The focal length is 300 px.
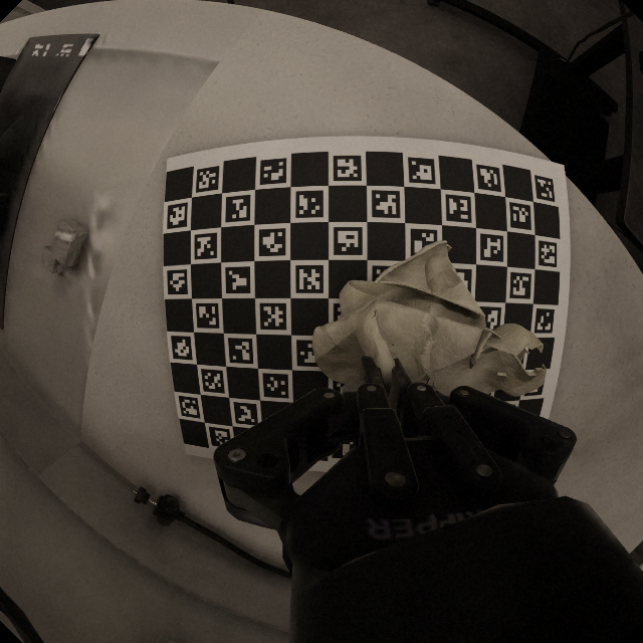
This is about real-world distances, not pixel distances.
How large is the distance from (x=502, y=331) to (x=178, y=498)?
42.7 cm

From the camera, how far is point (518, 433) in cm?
9.2

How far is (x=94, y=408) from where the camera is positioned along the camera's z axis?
1.040ft

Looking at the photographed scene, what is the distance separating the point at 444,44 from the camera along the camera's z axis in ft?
2.694

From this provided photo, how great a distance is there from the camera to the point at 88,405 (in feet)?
1.043

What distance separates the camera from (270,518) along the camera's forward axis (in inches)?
2.81

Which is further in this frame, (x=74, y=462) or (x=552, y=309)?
(x=74, y=462)

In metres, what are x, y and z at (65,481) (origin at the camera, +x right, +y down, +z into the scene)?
(-0.355, 0.222, 0.270)

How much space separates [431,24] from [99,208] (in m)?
1.477

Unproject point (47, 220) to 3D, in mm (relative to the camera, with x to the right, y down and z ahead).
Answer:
(-357, -132, 264)

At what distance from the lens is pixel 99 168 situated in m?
0.243

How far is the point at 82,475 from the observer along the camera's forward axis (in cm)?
29.9

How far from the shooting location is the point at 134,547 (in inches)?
10.33

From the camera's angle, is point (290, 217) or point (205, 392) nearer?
point (290, 217)

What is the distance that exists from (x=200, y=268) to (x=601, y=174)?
1.027m

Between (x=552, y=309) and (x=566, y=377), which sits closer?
(x=552, y=309)

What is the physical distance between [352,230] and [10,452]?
1.771 ft
